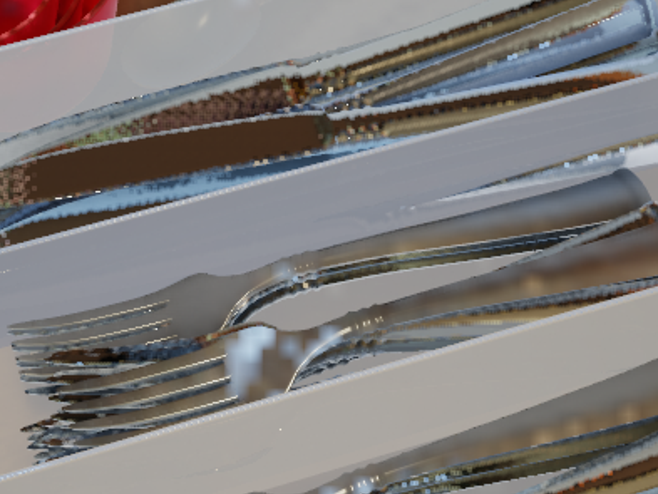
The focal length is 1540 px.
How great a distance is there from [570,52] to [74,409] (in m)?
0.200

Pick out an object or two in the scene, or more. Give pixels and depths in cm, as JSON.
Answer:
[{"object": "forks", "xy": [647, 396], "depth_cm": 42.1}, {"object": "table knife", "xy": [200, 149], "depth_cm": 45.8}, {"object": "dinner fork", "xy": [622, 191], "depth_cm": 47.0}]

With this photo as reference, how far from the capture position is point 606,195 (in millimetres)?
469

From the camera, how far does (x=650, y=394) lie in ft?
1.383

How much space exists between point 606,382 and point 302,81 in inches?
5.41

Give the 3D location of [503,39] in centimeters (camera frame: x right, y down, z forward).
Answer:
(5.5, -6.5, 49.0)

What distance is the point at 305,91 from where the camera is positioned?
485mm

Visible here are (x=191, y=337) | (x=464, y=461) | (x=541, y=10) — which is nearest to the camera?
(x=464, y=461)

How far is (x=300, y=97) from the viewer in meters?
0.485

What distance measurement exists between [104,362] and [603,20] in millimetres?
197

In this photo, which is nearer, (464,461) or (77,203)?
(464,461)

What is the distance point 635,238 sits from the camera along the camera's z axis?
446 millimetres

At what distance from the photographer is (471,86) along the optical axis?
0.489 m

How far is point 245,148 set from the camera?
45.8 cm

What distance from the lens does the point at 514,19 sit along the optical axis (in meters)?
0.496

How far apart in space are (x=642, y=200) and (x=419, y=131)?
70 millimetres

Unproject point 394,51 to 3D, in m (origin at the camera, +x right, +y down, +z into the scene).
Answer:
(0.021, -0.062, 0.491)
